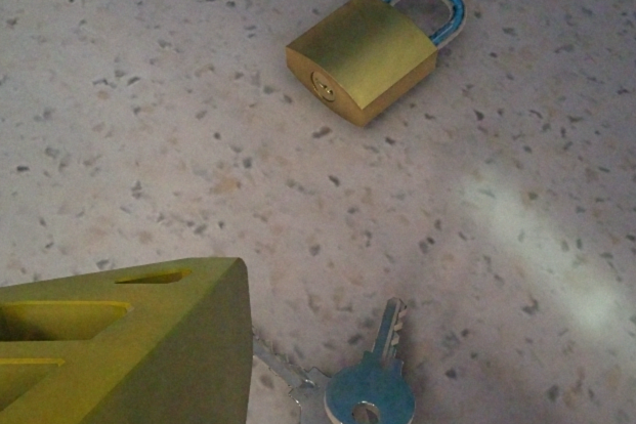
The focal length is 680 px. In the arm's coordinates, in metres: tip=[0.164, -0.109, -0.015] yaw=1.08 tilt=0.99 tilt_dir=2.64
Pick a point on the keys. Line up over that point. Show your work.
Keys: at (371, 384)
Spot straight below the gripper: (437, 419)
Gap right in the image ~ -0.012 m
Gap up in the image ~ 0.004 m
Image right, in the arm's axes = (cos(yaw), sin(yaw)) = (cos(1.08), sin(1.08)) = (0.471, 0.882)
Image up, in the arm's axes = (-sin(yaw), cos(yaw)) = (-0.882, 0.471)
Move = gap right * image right + gap up * image up = -0.012 * (0.471, 0.882) + 0.004 * (-0.882, 0.471) = (-0.009, -0.009) m
New position = tip + move = (0.164, -0.109) + (-0.009, -0.009) = (0.155, -0.118) m
Distance to move = sqrt((-0.009)**2 + (-0.009)**2) = 0.013 m
Lined up before moving (within 0.02 m)? 0.013 < 0.02, so yes
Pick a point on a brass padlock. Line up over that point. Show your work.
Brass padlock: at (357, 64)
Spot straight below the gripper: (437, 419)
Gap right in the image ~ -0.015 m
Gap up in the image ~ 0.074 m
Image right, in the arm's axes = (cos(yaw), sin(yaw)) = (cos(1.08), sin(1.08)) = (0.471, 0.882)
Image up, in the arm's axes = (-sin(yaw), cos(yaw)) = (-0.882, 0.471)
Move = gap right * image right + gap up * image up = -0.015 * (0.471, 0.882) + 0.074 * (-0.882, 0.471) = (-0.072, 0.022) m
New position = tip + move = (0.164, -0.109) + (-0.072, 0.022) = (0.092, -0.087) m
Distance to move = sqrt((-0.072)**2 + 0.022**2) = 0.075 m
Lined up before moving (within 0.02 m)? 0.075 >= 0.02, so no
